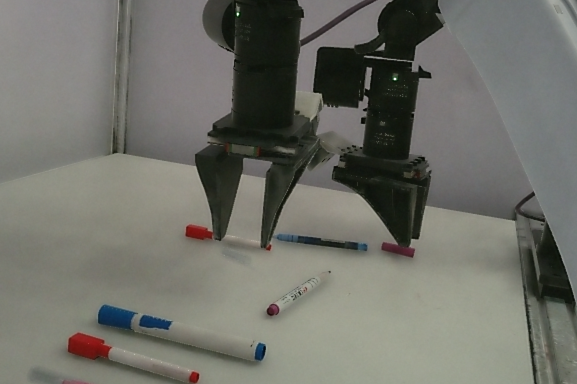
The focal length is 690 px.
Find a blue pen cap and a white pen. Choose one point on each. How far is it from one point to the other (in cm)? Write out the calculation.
Blue pen cap: at (119, 319), depth ≈ 56.4 cm
White pen: at (235, 348), depth ≈ 53.8 cm
Gap across the image ≈ 9.9 cm
Depth gap = 56.4 - 53.8 = 2.6 cm
Straight-line distance = sqrt(gap across the image^2 + depth gap^2) = sqrt(9.9^2 + 2.6^2) = 10.2 cm
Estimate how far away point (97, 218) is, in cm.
85.8
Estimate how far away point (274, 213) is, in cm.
59.7
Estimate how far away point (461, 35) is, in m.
0.34
